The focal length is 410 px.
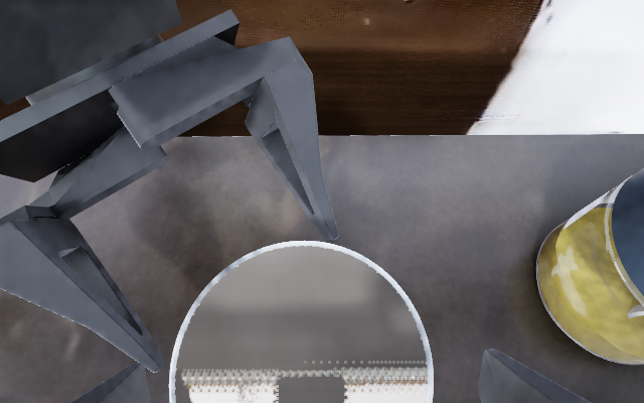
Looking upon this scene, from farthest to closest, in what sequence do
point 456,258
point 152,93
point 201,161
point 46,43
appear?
point 201,161, point 456,258, point 152,93, point 46,43

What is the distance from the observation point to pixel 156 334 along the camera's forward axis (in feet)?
0.755

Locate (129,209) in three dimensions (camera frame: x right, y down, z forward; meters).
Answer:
(-0.124, 0.005, 0.262)

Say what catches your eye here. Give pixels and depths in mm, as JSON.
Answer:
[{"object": "coriander powder jar", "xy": [579, 267], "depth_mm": 209}]

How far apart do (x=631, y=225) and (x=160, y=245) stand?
0.243 m

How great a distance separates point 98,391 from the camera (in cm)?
8.8

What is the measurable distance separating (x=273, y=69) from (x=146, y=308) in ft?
0.527

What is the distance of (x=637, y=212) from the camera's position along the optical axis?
0.166 m

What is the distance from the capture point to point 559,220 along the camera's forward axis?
0.266 meters

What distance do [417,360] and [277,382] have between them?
0.041 m

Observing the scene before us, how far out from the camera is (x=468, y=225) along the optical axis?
263 millimetres

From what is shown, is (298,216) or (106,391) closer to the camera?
(106,391)

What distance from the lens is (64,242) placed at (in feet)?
0.521

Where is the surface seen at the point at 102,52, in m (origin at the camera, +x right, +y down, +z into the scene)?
(-0.049, -0.033, 0.092)

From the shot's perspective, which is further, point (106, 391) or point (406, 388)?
point (406, 388)

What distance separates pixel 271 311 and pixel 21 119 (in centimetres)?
10.1

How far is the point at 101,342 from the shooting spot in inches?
8.98

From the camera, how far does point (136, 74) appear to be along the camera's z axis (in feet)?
0.465
